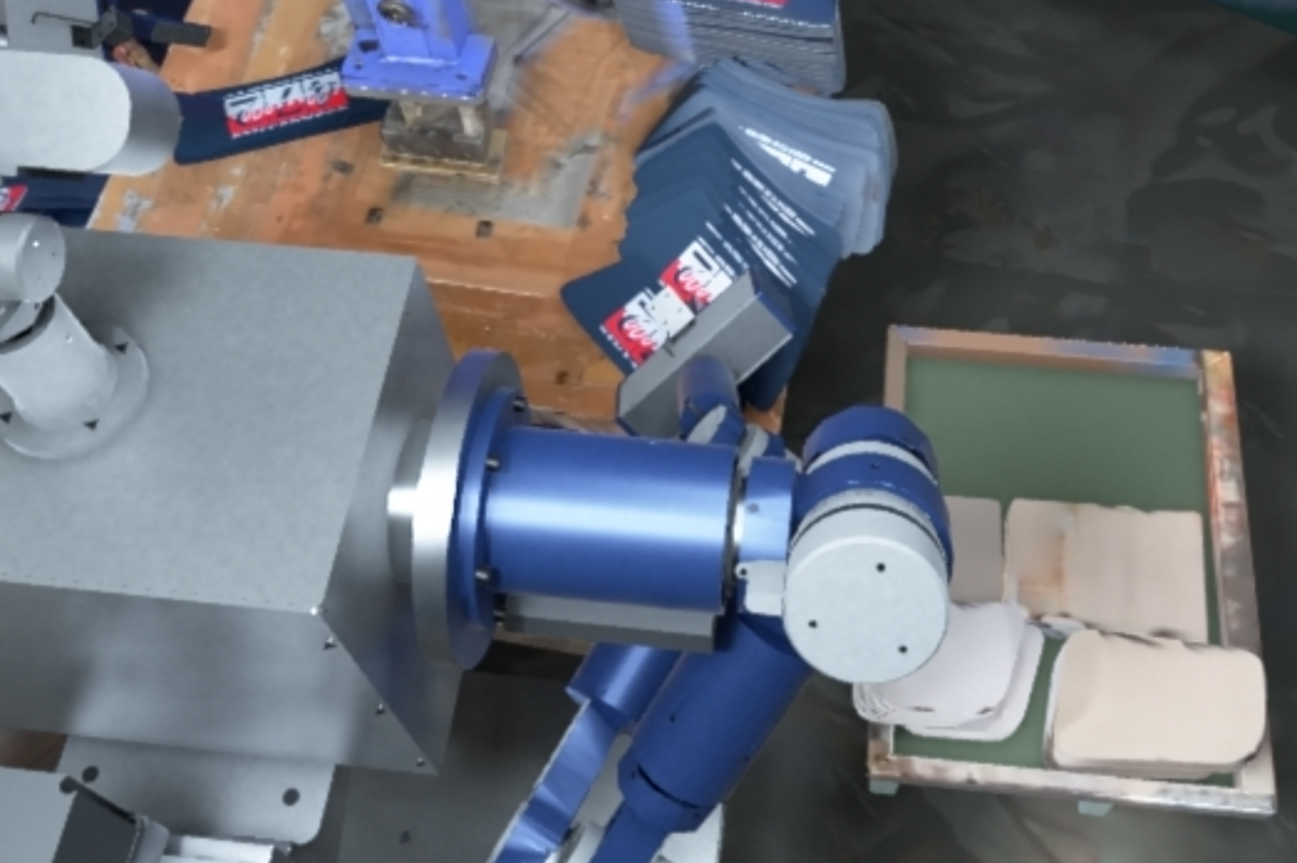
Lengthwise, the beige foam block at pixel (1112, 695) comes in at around 0.2 m.
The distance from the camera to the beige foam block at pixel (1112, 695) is 1.4 m.
